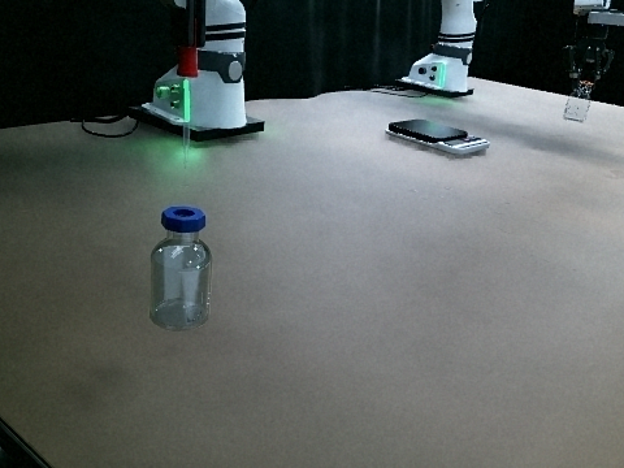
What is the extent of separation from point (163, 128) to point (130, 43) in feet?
0.720

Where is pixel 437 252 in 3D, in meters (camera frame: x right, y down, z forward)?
(0.162, 0.024, 0.742)

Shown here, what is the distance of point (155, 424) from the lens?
0.414 metres

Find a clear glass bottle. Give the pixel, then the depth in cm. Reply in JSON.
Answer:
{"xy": [581, 105], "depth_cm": 145.4}

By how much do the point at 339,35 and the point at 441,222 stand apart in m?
1.056

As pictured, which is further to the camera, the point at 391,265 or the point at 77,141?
the point at 77,141

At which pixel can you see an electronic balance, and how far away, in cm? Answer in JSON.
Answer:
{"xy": [414, 130], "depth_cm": 125.4}

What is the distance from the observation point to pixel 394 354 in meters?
0.524

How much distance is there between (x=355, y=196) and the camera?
908 mm

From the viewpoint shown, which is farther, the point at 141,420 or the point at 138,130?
the point at 138,130

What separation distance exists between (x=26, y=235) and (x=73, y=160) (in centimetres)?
29.0

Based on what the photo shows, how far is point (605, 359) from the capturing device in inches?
21.70

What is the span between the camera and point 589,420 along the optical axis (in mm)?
465

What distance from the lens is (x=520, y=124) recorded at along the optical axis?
5.354 ft

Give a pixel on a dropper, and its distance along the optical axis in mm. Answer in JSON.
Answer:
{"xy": [185, 63], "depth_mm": 455}

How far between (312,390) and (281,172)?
0.570 metres

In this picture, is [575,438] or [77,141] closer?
[575,438]

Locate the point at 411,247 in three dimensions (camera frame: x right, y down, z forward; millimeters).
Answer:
(130, 18, 749)

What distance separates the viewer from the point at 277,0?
1.483m

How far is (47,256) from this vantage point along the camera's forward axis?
0.625 meters
